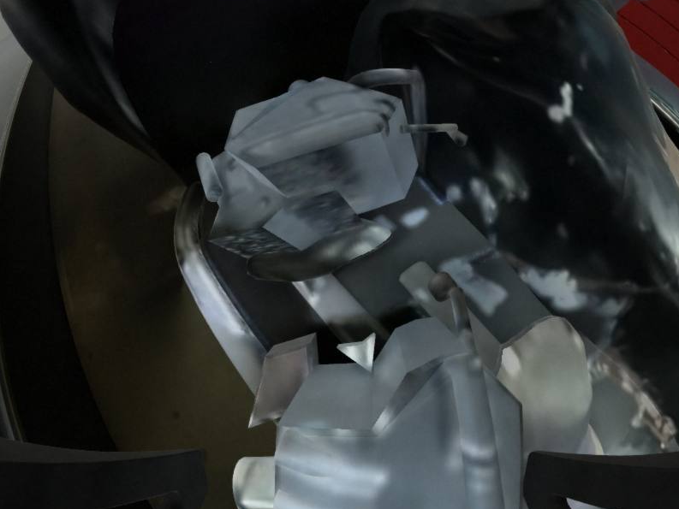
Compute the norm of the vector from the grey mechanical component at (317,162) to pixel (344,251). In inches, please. 2.2 inches
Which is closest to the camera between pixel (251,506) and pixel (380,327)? Pixel (251,506)
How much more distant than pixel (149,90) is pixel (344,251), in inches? 1.8 inches
